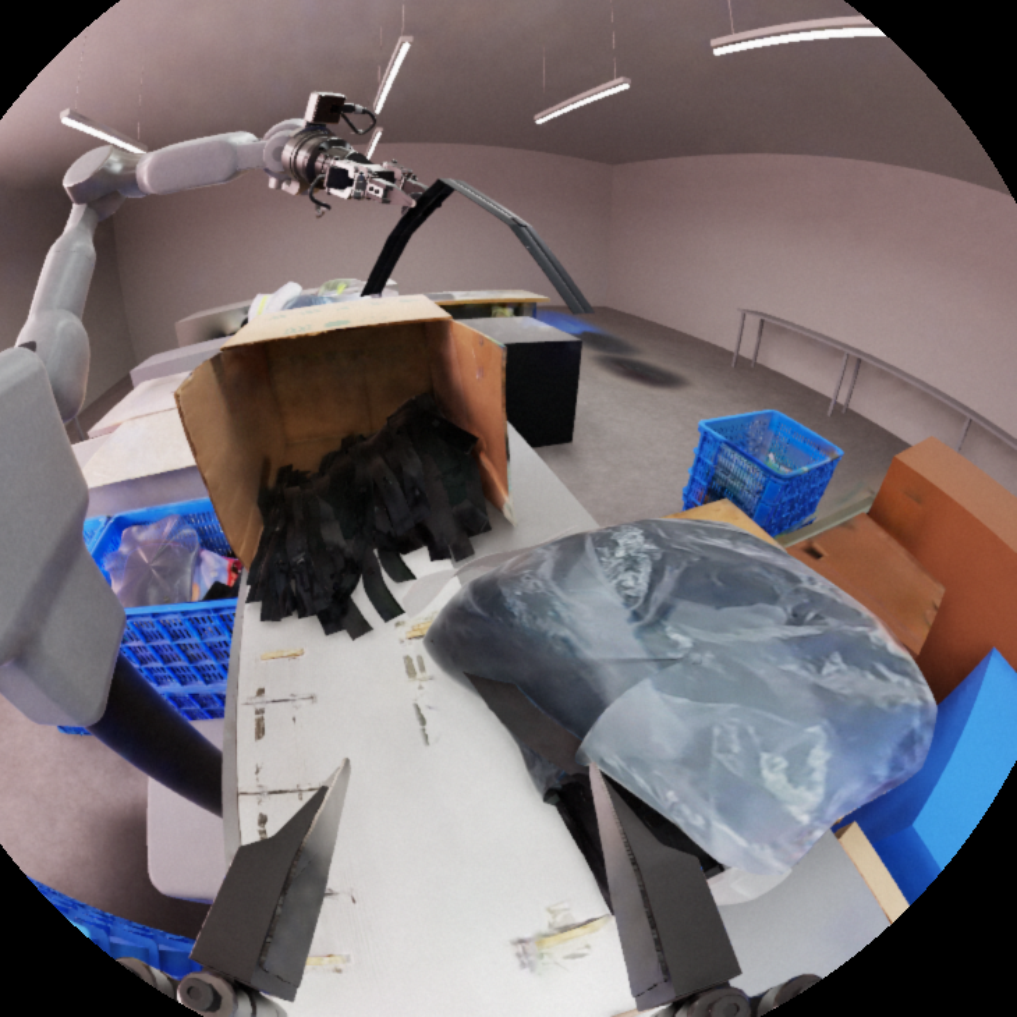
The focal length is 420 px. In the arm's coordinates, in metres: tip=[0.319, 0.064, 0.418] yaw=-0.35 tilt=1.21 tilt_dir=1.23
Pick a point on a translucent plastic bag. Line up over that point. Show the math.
Translucent plastic bag: pixel (679, 686)
Where the gripper would land: (478, 867)
Gap right in the image ~ 0.157 m
Gap up in the image ~ 0.114 m
Image right, in the arm's axes = (cos(yaw), sin(yaw)) = (cos(-0.35), sin(-0.35)) = (0.939, -0.343)
Image up, in the arm's axes = (-sin(yaw), cos(yaw)) = (0.343, 0.939)
Move = gap right * image right + gap up * image up = 0.157 * (0.939, -0.343) + 0.114 * (0.343, 0.939) = (0.187, 0.053) m
Goal = tip + move = (0.319, 0.064) + (0.187, 0.053) = (0.506, 0.117) m
Distance to move = sqrt(0.187**2 + 0.053**2) = 0.194 m
Lined up already (within 0.02 m)? 0.194 >= 0.02, so no
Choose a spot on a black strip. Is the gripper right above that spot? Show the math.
Black strip: pixel (381, 269)
Where the gripper would land: (478, 867)
Gap right in the image ~ -0.107 m
Gap up in the image ~ 0.425 m
Image right, in the arm's axes = (cos(yaw), sin(yaw)) = (cos(-0.35), sin(-0.35)) = (0.939, -0.343)
Image up, in the arm's axes = (-sin(yaw), cos(yaw)) = (0.343, 0.939)
Move = gap right * image right + gap up * image up = -0.107 * (0.939, -0.343) + 0.425 * (0.343, 0.939) = (0.045, 0.436) m
Goal = tip + move = (0.319, 0.064) + (0.045, 0.436) = (0.364, 0.500) m
Distance to move = sqrt(0.045**2 + 0.436**2) = 0.438 m
Lined up (within 0.02 m)? 0.438 >= 0.02, so no
